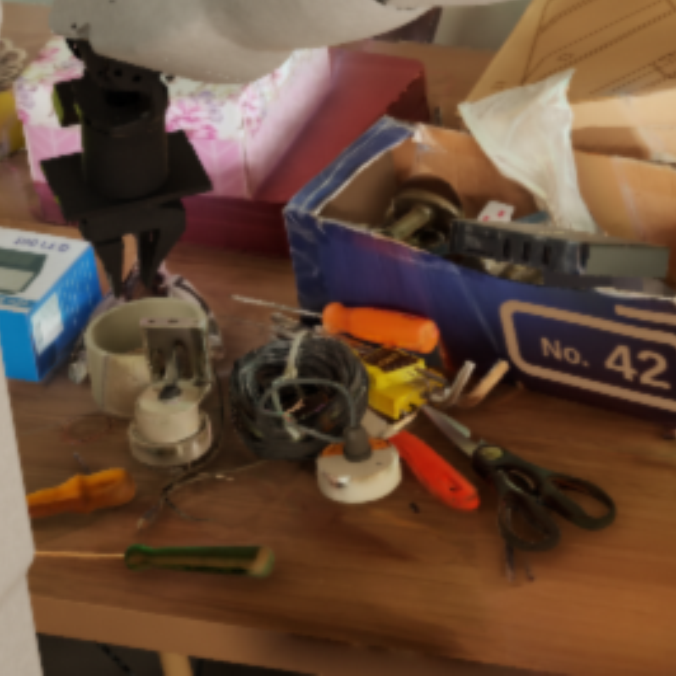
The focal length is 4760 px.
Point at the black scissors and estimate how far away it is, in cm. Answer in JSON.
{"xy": [494, 456], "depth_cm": 322.8}
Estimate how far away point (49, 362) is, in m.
3.409
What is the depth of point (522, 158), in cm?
340.6
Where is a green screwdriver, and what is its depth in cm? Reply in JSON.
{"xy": [146, 560], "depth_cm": 316.1}
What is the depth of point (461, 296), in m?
3.308
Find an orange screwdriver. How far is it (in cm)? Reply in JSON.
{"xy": [390, 326], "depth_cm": 334.0}
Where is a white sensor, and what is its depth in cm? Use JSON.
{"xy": [161, 412], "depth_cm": 327.3}
